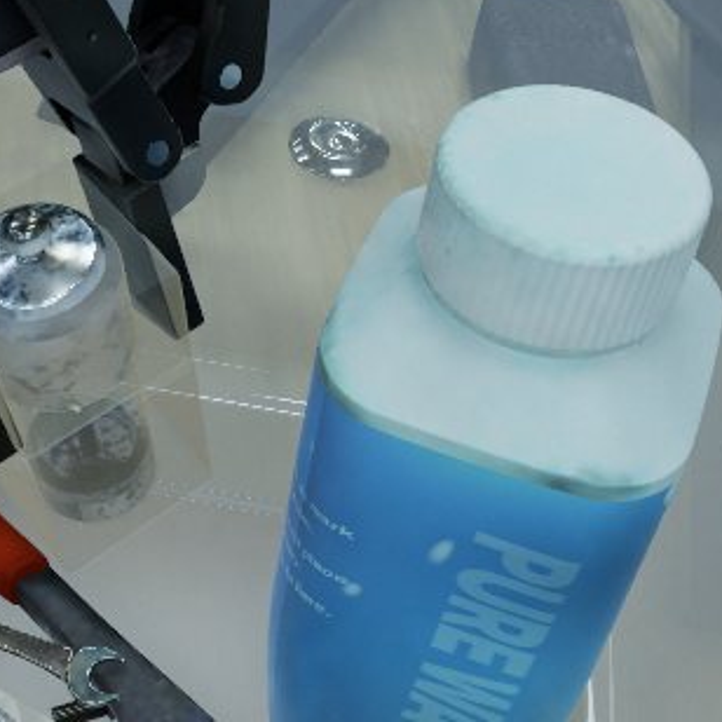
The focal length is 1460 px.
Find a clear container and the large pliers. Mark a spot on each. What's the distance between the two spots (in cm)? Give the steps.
Clear container: at (90, 477), depth: about 29.4 cm
Large pliers: at (50, 608), depth: about 31.2 cm
Difference in the image plane: about 3.1 cm
Depth difference = 31.2 - 29.4 = 1.8 cm
Straight-line distance = sqrt(difference in the image plane^2 + depth difference^2) = sqrt(3.1^2 + 1.8^2) = 3.6 cm
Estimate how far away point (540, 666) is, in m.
0.24
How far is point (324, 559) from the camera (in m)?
0.24
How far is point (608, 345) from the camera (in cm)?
20.9
